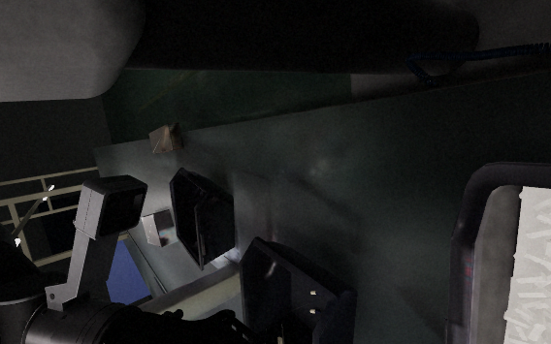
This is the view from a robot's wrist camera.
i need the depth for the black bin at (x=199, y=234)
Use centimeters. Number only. 40.5
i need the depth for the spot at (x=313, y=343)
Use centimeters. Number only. 21.9
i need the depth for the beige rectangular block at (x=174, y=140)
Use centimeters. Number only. 57.5
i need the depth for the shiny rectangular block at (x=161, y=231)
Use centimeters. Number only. 78.9
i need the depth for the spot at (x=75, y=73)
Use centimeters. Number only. 15.1
